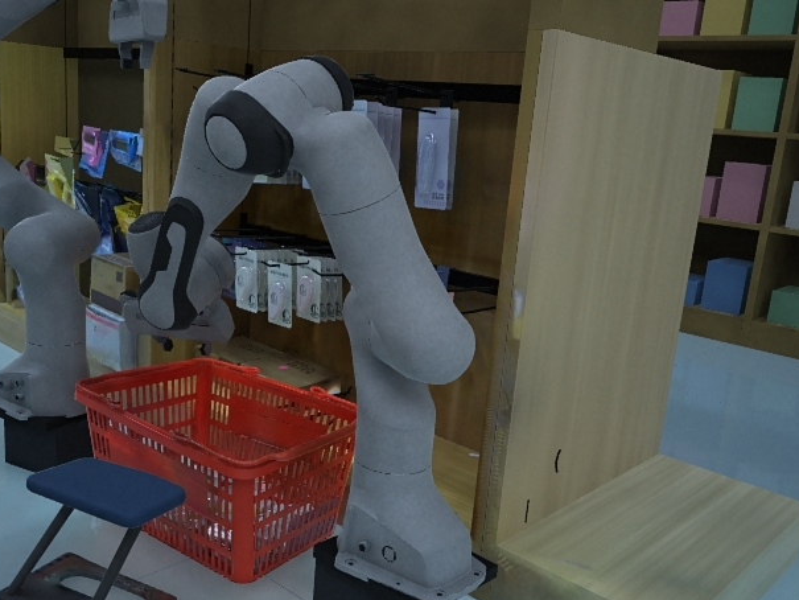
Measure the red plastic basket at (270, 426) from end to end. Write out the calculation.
True size ~ 45.4 cm
Edges: (90, 434), (341, 500)
Apparent size = sqrt((341 - 90)**2 + (500 - 434)**2) = 260 px
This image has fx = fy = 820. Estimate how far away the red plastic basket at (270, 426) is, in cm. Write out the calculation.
Distance from the camera = focal length * true size / apparent size = 820 * 45.4 / 260 = 143.2 cm
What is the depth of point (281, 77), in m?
1.01
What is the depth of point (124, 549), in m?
1.13
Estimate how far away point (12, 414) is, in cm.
157.2
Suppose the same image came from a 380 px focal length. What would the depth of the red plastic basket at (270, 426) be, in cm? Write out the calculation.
Distance from the camera = focal length * true size / apparent size = 380 * 45.4 / 260 = 66.4 cm
